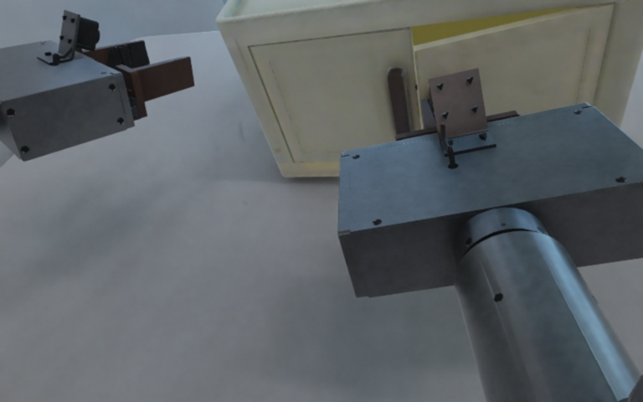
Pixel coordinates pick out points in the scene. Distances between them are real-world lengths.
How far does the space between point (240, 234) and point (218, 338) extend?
113 millimetres

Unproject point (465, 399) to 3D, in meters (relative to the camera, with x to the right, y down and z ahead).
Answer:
(0.098, 0.135, 0.317)

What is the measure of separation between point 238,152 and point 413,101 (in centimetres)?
25.0

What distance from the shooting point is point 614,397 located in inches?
4.90

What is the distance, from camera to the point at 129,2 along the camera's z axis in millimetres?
929

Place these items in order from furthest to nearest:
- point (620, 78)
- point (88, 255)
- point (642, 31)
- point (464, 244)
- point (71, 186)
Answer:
point (71, 186)
point (88, 255)
point (620, 78)
point (642, 31)
point (464, 244)

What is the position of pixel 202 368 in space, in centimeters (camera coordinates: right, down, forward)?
(-9.8, 13.7, 38.1)

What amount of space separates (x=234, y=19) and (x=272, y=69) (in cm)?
5.0

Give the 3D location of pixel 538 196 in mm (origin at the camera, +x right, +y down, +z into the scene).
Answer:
(95, -2, 204)

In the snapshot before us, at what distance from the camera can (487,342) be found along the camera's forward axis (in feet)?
0.522

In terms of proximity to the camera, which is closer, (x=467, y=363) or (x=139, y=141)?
(x=467, y=363)

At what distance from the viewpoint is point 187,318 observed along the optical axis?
41.7 centimetres

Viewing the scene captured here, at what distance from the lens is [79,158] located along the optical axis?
2.099 feet

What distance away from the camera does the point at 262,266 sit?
0.436 m

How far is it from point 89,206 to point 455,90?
1.552 ft

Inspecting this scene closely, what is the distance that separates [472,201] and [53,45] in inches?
15.39

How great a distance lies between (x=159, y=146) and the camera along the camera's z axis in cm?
61.2

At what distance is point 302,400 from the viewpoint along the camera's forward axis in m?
0.343

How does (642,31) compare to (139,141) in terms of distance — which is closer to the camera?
(642,31)

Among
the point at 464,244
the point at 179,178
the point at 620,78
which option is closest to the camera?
the point at 464,244

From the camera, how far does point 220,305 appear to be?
16.47 inches

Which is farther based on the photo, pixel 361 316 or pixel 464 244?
pixel 361 316
